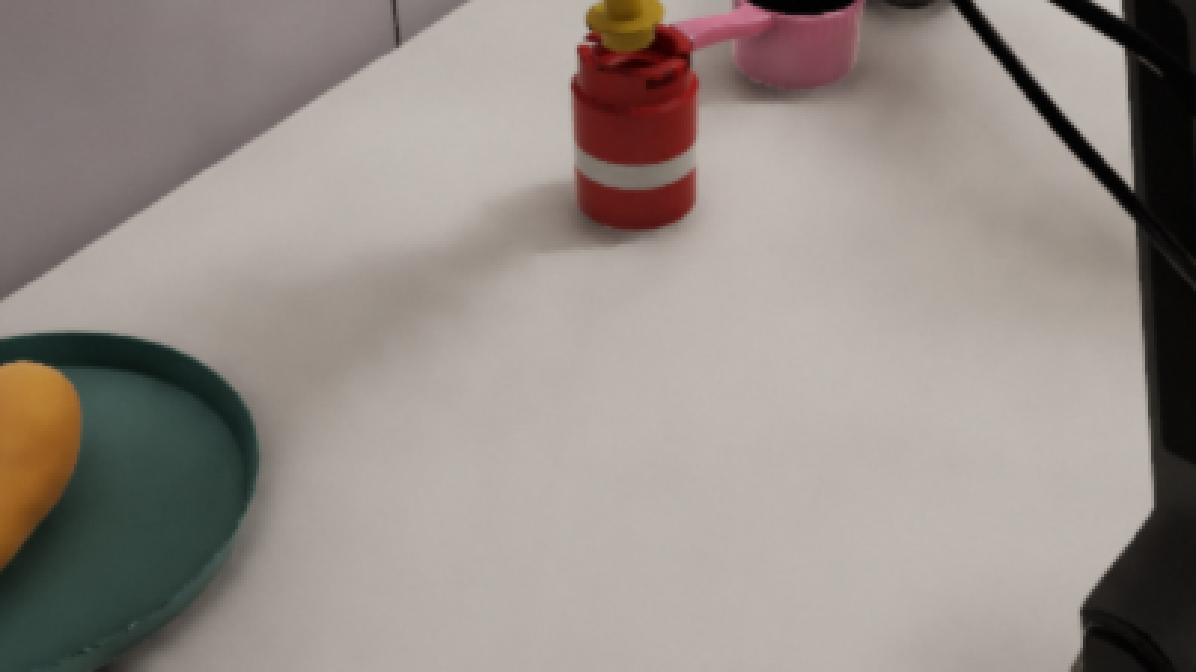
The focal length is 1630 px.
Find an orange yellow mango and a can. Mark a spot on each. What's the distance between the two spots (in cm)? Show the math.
Orange yellow mango: pixel (10, 483), depth ≈ 68.4 cm
Can: pixel (644, 120), depth ≈ 87.1 cm
Difference across the image ≈ 31.2 cm
Depth difference = 87.1 − 68.4 = 18.7 cm
Distance = √(difference across the image² + depth difference²) = √(31.2² + 18.7²) = 36.4 cm
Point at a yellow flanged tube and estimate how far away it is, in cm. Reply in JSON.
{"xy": [632, 16], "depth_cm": 84.4}
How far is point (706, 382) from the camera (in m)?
0.81
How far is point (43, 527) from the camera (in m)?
0.73
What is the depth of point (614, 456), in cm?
76.8
